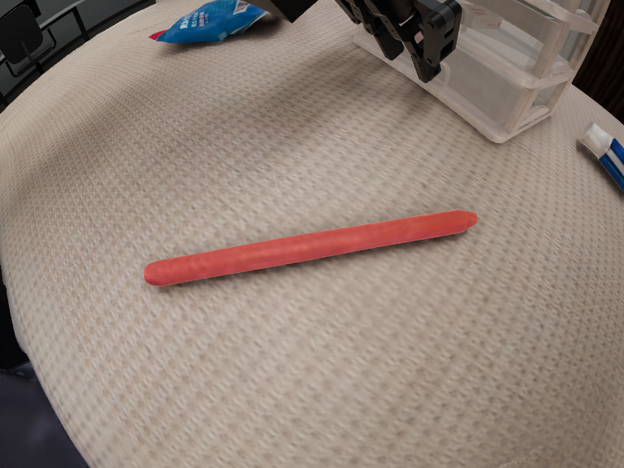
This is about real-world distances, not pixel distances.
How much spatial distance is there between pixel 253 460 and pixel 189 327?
7.7 cm

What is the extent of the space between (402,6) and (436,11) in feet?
0.084

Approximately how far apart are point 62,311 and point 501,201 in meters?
0.320

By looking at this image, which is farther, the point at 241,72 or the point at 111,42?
the point at 111,42

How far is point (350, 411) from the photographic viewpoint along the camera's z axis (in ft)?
0.388

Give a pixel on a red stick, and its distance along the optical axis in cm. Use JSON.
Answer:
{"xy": [229, 261], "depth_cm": 14.1}

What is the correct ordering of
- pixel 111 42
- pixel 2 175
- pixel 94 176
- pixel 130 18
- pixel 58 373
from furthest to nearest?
pixel 130 18 → pixel 111 42 → pixel 2 175 → pixel 94 176 → pixel 58 373

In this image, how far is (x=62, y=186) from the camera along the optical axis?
0.195 meters

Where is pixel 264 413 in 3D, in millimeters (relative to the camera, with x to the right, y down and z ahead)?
(-23, 87, 118)

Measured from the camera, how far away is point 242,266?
142 millimetres

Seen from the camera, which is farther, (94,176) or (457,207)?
(94,176)

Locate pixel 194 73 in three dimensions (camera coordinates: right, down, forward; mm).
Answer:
(-131, -179, 266)

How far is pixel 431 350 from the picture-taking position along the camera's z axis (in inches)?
5.14

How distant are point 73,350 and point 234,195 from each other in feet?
0.499

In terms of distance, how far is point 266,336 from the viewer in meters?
0.137

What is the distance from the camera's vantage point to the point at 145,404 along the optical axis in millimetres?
117

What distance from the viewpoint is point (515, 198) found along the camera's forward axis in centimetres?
17.6

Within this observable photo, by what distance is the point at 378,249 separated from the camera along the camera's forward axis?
0.159 meters

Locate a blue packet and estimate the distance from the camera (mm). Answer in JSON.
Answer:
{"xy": [206, 24], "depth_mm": 292}
